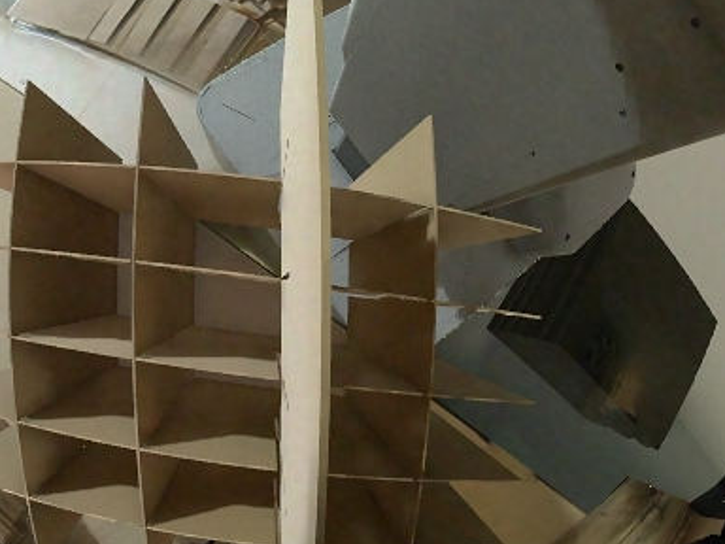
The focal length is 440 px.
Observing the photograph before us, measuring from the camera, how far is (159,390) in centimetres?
25.8

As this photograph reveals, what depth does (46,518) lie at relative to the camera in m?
0.20

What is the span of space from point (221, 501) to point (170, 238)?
7.54 inches

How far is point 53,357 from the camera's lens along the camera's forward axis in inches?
9.60

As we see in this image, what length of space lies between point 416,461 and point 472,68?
232 mm

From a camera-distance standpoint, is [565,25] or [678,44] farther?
[565,25]

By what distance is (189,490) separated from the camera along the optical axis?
0.26m

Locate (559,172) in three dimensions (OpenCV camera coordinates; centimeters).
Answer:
(11.3, -5.6, 23.0)

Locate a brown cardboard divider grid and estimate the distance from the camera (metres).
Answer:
[216, 486], 0.280 metres

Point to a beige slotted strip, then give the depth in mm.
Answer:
(321, 289), 66 mm

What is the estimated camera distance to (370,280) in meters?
0.36

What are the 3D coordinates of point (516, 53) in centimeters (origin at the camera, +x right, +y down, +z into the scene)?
(8.2, -10.9, 19.8)

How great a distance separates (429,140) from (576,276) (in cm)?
59.2

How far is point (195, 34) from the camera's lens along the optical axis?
77.5 cm

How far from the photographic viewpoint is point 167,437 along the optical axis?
0.23m

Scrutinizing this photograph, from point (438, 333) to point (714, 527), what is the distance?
0.47 m

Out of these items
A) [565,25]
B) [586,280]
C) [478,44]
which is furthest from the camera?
[586,280]

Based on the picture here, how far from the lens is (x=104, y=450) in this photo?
288 millimetres

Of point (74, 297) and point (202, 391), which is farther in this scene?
point (202, 391)
